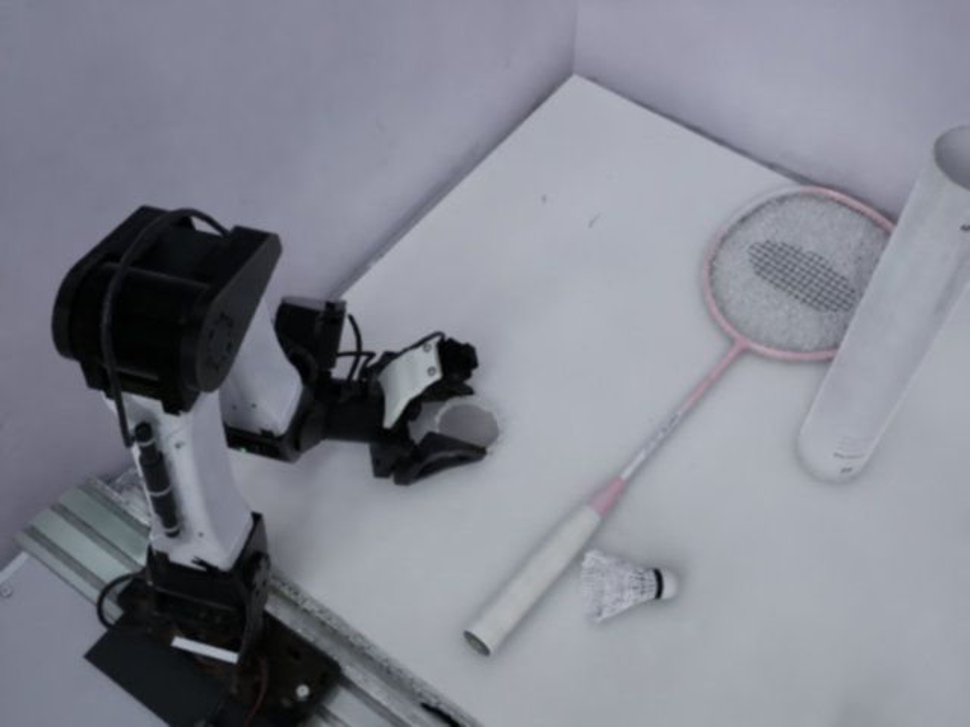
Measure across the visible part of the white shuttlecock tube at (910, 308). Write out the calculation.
Actual span ≈ 6.3 cm
Opposite edges: (867, 289), (945, 325)
Span in pixels = √((945 − 867)² + (325 − 289)²) = 86 px
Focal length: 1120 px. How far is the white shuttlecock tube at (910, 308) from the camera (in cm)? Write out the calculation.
Distance from the camera = focal length × actual span / span in pixels = 1120 × 6.3 / 86 = 82.0 cm
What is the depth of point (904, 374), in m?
0.903
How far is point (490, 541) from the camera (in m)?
1.013
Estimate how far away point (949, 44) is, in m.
1.059
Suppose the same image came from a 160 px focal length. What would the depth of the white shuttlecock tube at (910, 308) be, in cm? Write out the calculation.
Distance from the camera = focal length × actual span / span in pixels = 160 × 6.3 / 86 = 11.7 cm
